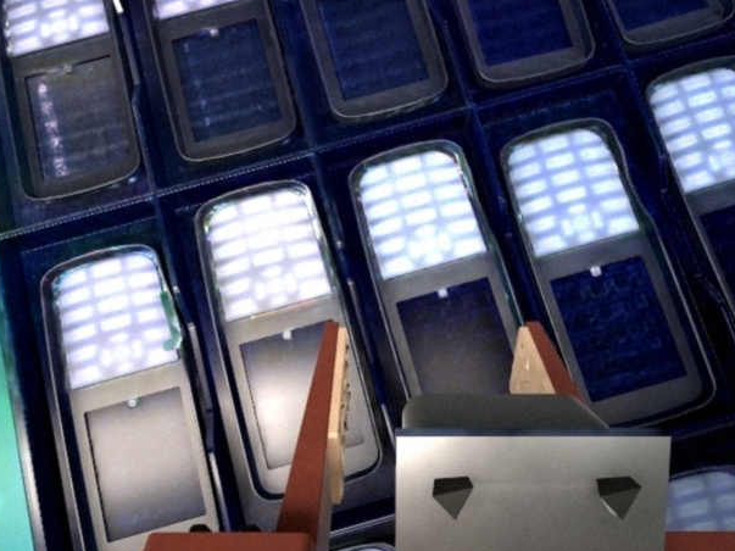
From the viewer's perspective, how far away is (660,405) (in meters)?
0.199

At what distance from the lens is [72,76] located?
0.765ft

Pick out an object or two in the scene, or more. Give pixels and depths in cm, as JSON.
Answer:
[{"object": "handset", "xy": [61, 22], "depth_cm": 23.4}]

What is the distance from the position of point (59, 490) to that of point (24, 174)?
0.128 meters

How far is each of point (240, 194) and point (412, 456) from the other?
0.182m

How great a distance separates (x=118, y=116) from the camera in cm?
22.9

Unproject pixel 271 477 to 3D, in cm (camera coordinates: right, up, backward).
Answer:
(-3.7, -7.7, -20.2)

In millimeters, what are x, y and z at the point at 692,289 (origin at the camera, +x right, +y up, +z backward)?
(128, -6, -206)

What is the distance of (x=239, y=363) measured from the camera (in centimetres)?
21.0

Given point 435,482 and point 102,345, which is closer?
point 435,482

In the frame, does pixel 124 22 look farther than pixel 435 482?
Yes

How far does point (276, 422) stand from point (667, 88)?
21.1 cm

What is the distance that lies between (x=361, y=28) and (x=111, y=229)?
138 mm

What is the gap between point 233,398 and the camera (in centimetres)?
20.2

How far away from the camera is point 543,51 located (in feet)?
0.748

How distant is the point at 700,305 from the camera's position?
204 millimetres

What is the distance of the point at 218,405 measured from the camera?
8.22 inches

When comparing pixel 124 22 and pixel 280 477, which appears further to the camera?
pixel 124 22
